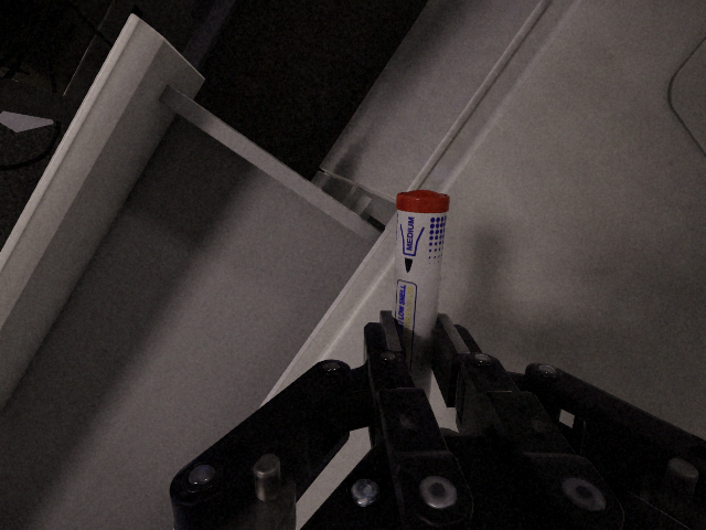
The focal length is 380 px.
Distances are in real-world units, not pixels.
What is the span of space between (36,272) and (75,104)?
0.41 m

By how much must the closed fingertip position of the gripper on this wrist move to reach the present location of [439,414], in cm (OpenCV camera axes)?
(3.7, 7.7, 10.5)

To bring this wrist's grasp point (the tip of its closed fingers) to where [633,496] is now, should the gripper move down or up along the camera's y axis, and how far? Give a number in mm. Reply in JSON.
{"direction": "down", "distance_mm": 17}

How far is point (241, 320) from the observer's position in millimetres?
429

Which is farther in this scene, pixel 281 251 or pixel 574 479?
pixel 281 251

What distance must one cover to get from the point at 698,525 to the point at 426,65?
518mm

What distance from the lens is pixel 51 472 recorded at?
439mm

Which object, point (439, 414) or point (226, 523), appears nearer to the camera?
point (226, 523)

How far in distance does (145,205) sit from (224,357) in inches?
7.22

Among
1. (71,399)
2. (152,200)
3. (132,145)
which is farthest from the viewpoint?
(71,399)

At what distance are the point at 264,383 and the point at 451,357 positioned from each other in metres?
0.37

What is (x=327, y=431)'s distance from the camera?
0.12 m

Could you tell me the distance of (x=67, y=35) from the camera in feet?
2.43

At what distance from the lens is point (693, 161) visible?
253 mm

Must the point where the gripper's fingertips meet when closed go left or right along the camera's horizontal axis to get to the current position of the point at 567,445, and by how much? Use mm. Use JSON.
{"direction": "right", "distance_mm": 20}

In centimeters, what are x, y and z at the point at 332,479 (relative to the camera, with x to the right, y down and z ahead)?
(-1.5, 15.3, 27.4)

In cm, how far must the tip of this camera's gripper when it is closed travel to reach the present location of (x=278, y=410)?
8.4

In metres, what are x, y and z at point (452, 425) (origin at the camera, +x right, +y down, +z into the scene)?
(0.073, 0.117, 0.279)

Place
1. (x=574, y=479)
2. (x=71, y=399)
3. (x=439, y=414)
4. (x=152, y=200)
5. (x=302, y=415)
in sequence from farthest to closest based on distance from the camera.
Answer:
1. (x=71, y=399)
2. (x=152, y=200)
3. (x=439, y=414)
4. (x=302, y=415)
5. (x=574, y=479)

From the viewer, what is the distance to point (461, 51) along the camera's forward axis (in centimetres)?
38.0

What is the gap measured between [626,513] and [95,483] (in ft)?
1.84

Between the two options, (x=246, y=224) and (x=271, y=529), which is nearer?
(x=271, y=529)

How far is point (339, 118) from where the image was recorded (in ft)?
3.47

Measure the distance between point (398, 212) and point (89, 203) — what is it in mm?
268

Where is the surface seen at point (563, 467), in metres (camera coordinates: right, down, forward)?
(0.040, 0.038, 0.073)

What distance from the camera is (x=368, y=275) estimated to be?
0.25 meters

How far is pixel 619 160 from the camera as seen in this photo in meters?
0.24
